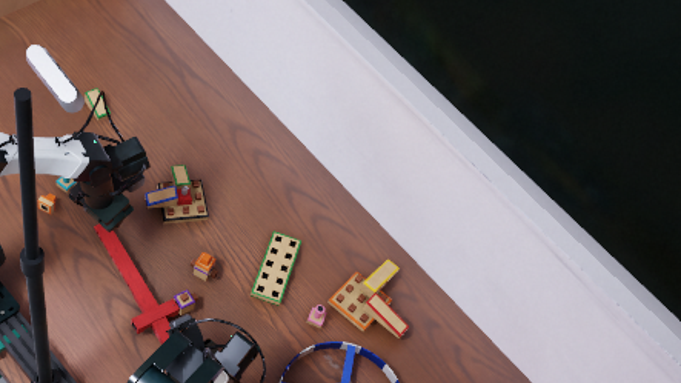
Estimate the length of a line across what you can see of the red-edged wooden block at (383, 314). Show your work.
Actual span ~ 9.6 cm
Opposite edges: (368, 299), (402, 333)
Span in pixels = sqrt((402 - 368)**2 + (333 - 299)**2) = 48 px
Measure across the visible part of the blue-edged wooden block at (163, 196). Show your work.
Actual span ~ 6.8 cm
Opposite edges: (146, 199), (178, 195)
Span in pixels = sqrt((178 - 146)**2 + (199 - 195)**2) = 32 px
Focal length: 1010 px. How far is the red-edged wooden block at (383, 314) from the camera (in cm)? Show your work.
Distance from the camera = focal length * actual span / span in pixels = 1010 * 9.6 / 48 = 202.0 cm
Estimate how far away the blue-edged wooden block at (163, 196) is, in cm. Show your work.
Distance from the camera = focal length * actual span / span in pixels = 1010 * 6.8 / 32 = 214.6 cm
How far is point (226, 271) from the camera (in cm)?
208.2
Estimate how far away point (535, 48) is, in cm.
168.2
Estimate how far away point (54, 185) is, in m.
2.126
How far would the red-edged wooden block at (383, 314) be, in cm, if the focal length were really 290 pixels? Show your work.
Distance from the camera = focal length * actual span / span in pixels = 290 * 9.6 / 48 = 58.0 cm
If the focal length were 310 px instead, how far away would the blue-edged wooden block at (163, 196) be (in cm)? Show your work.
Distance from the camera = focal length * actual span / span in pixels = 310 * 6.8 / 32 = 65.9 cm
